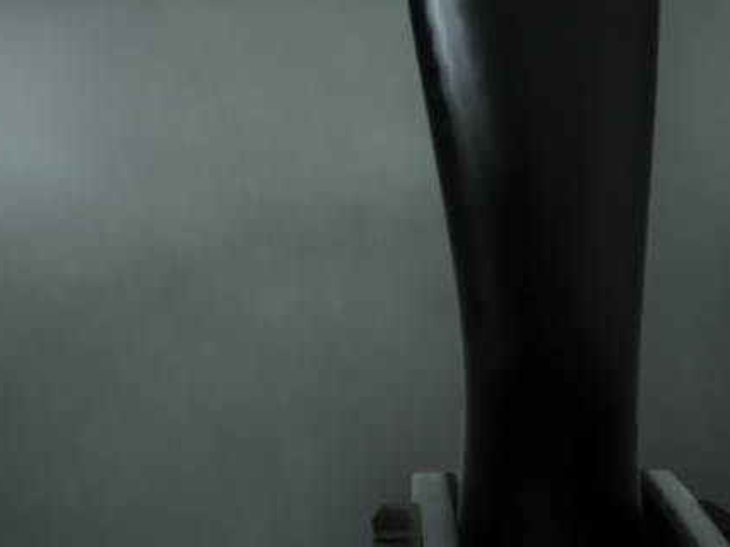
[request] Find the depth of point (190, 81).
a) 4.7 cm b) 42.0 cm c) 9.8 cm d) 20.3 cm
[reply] d) 20.3 cm
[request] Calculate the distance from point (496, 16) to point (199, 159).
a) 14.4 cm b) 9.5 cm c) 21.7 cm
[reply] b) 9.5 cm
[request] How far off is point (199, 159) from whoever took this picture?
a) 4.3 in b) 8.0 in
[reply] b) 8.0 in
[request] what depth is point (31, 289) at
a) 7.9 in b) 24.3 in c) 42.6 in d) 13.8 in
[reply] a) 7.9 in
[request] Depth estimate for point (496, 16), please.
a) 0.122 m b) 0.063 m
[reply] a) 0.122 m
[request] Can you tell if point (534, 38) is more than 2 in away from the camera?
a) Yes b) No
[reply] a) Yes
